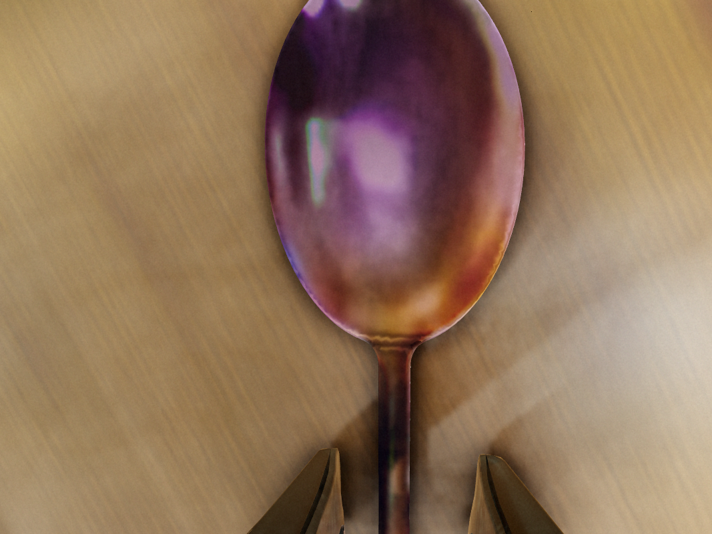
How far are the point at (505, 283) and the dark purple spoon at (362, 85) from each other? I'd say 4.0cm.
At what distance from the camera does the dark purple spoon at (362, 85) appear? The dark purple spoon at (362, 85) sits about 8.1cm away.
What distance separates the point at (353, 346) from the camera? About 9.6cm.
